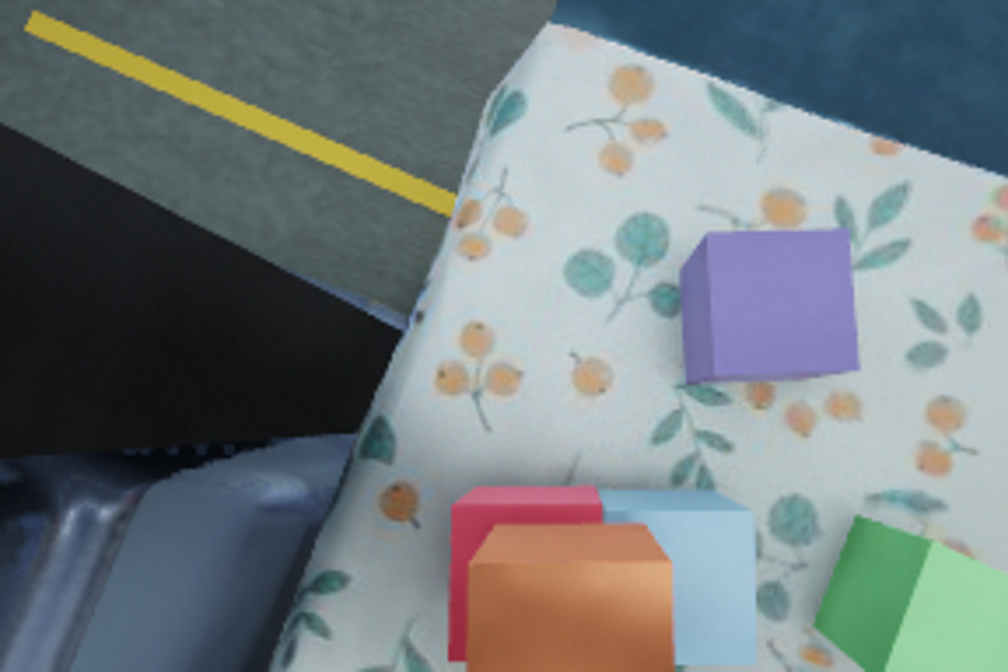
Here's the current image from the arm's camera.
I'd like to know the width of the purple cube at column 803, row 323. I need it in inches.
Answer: About 3.4 in across.
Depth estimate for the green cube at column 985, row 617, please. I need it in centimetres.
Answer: 25.3 cm or so.
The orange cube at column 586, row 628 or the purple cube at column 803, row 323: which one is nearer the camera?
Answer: The orange cube is closest.
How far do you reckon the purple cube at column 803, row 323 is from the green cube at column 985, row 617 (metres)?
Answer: Approximately 0.159 m.
